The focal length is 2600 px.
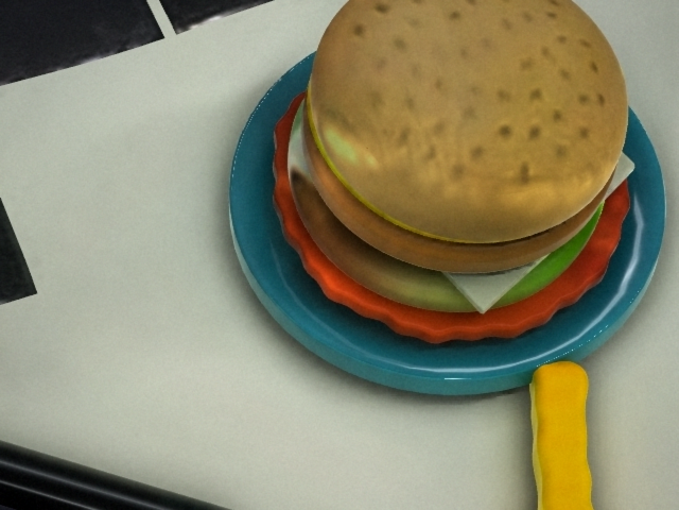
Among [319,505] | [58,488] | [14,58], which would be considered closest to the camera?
[58,488]

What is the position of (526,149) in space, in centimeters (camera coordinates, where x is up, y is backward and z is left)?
(2.2, -53.0, -3.8)

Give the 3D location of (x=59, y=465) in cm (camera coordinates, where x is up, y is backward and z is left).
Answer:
(-4.3, -52.7, 5.7)

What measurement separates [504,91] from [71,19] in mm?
139

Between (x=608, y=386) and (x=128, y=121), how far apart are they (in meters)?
0.13

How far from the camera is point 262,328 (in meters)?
0.58

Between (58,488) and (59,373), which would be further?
(59,373)

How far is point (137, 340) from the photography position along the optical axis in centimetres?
57.9

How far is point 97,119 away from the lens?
0.61 meters

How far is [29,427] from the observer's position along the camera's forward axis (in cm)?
56.6

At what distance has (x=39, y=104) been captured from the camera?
0.61m

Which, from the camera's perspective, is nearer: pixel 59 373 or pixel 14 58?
pixel 59 373

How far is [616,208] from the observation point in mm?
576

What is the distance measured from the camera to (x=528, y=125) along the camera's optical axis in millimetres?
531

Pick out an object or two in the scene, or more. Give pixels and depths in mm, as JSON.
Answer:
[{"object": "yellow stick", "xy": [555, 490], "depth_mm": 547}, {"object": "toy hamburger", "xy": [494, 135], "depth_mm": 529}]

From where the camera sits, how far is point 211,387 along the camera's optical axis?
57.3cm

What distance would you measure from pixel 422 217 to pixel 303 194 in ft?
0.13

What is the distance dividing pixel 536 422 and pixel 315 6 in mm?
129
